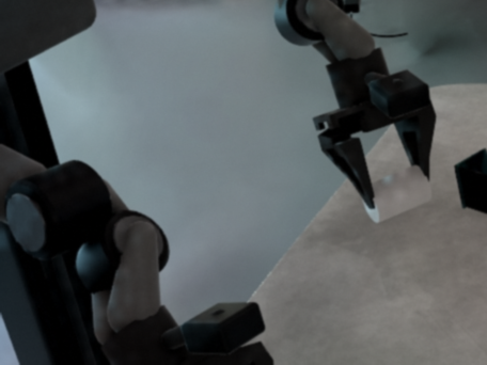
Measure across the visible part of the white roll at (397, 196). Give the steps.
Actual size ≈ 3.7 cm
Endpoints: (389, 176), (403, 211)
Size in the image = √((403 − 389)² + (211 − 176)²) = 38 px
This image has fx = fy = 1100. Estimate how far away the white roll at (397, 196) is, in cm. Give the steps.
Distance from the camera = focal length × actual size ÷ size in the image = 1100 × 3.7 ÷ 38 = 107.1 cm
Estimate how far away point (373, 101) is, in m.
1.000
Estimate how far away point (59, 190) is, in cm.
81.5
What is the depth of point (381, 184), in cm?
107.3
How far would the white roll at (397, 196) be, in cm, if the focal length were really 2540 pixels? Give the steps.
Distance from the camera = focal length × actual size ÷ size in the image = 2540 × 3.7 ÷ 38 = 247.3 cm
